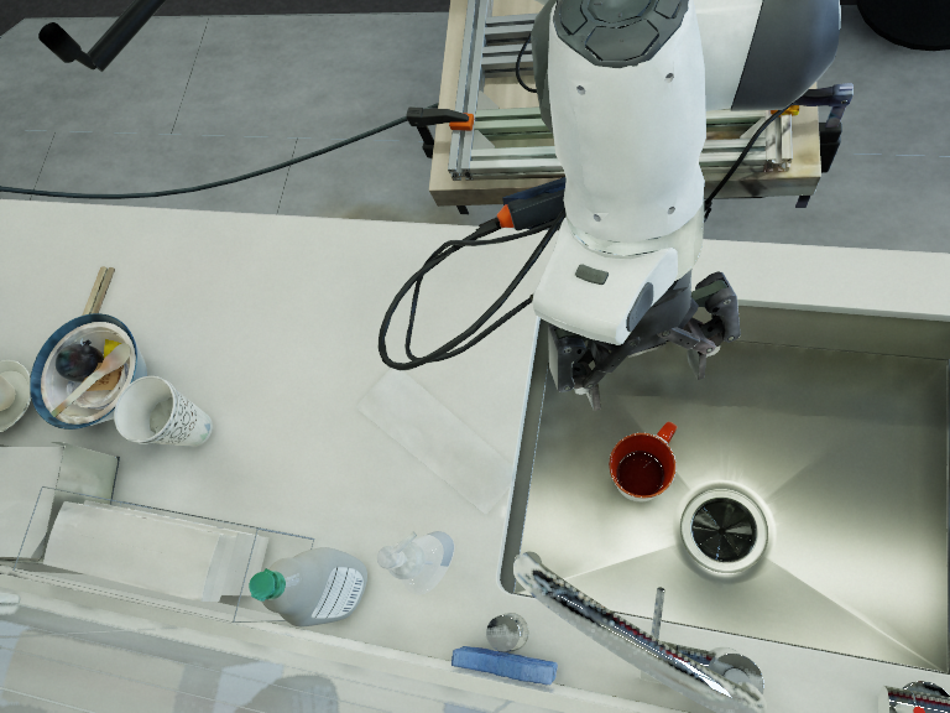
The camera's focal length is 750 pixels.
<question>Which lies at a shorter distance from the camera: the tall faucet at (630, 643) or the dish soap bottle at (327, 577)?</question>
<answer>The tall faucet.</answer>
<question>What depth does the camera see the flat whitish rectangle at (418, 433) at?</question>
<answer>101.9 cm.</answer>
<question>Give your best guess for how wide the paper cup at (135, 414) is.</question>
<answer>9.1 cm.</answer>
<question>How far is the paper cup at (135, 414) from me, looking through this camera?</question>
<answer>102.1 cm.</answer>
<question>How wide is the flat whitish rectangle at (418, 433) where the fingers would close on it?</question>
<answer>7.7 cm.</answer>
